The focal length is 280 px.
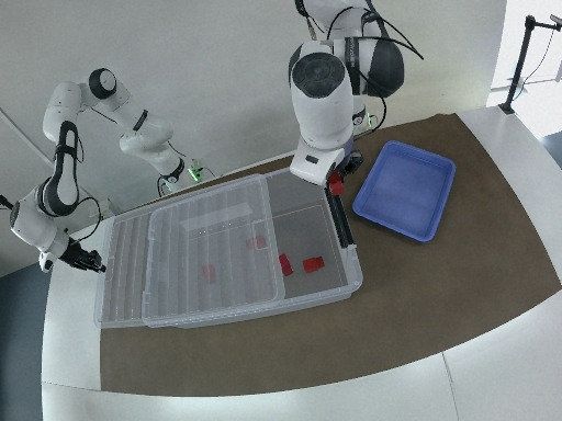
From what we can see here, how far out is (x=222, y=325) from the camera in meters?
0.77

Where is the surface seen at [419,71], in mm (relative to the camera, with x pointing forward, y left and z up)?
(1404, -855, 855)

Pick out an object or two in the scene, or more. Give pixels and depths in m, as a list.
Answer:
- blue tray [413,200]: 0.811 m
- red block [307,263]: 0.765 m

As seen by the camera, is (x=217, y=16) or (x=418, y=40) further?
(x=418, y=40)

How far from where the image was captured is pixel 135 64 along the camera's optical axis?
1109mm

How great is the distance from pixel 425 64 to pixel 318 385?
1724mm

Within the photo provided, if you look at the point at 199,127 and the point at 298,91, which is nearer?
the point at 298,91

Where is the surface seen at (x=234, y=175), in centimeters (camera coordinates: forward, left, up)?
(107.3, 18.4, 13.6)

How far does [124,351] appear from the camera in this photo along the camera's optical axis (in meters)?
0.79

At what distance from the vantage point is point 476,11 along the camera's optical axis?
3.390 ft

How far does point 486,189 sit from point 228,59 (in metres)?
1.26

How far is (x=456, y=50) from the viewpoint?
50.20 inches

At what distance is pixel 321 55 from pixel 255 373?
0.75 meters

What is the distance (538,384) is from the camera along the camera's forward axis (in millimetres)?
405

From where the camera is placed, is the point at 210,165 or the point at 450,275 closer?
the point at 450,275

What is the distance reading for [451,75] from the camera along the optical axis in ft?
4.69

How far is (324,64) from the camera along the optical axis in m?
0.32

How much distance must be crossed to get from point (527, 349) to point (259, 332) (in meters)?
0.78
